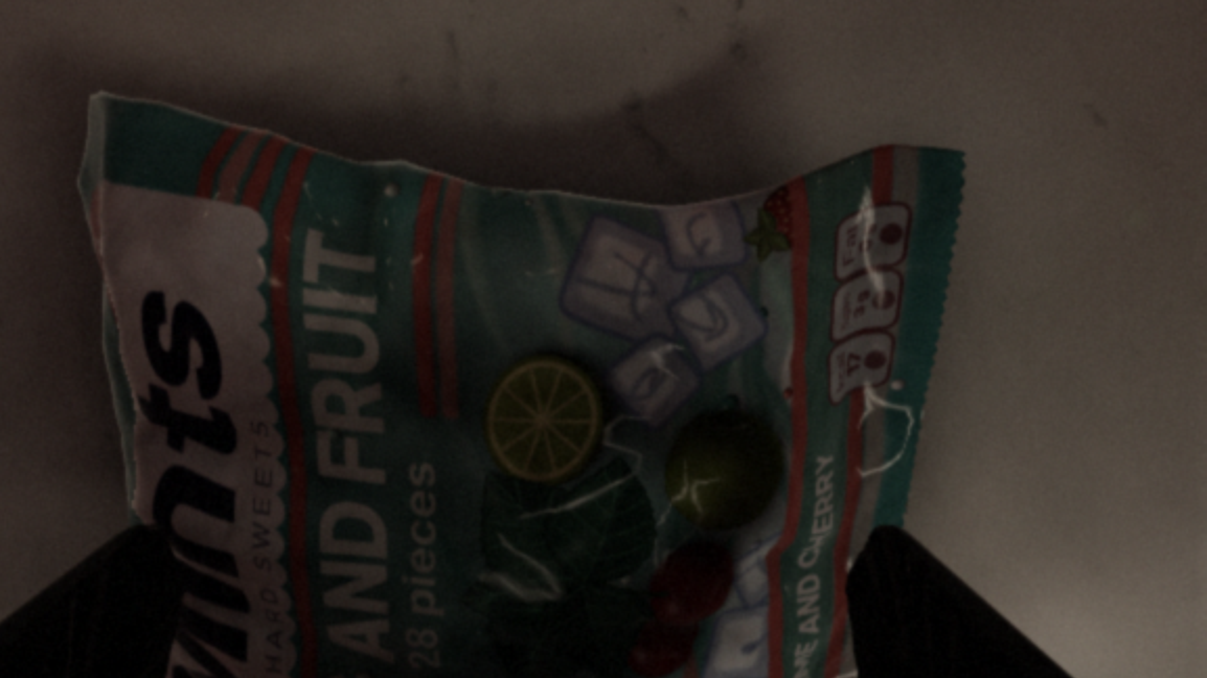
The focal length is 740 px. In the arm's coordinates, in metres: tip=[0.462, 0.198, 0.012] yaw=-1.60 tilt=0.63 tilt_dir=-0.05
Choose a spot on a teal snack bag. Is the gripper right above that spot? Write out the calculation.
Teal snack bag: pixel (664, 402)
Where the gripper would land: (508, 544)
Gap right in the picture: about 0.023 m
Gap up in the picture: about 0.021 m
Picture right, in the arm's axes = (cos(yaw), sin(yaw)) = (cos(-1.60), sin(-1.60)) = (-0.029, -1.000)
Picture up, in the arm's axes = (-sin(yaw), cos(yaw)) = (1.000, -0.029)
Move = gap right * picture right + gap up * picture up = 0.023 * (-0.029, -1.000) + 0.021 * (1.000, -0.029) = (0.020, -0.024) m
New position = tip + move = (0.462, 0.198) + (0.020, -0.024) = (0.482, 0.174) m
Length of the move = sqrt(0.020^2 + (-0.024)^2) = 0.031 m
Lined up (within 0.02 m)? 0.031 >= 0.02, so no
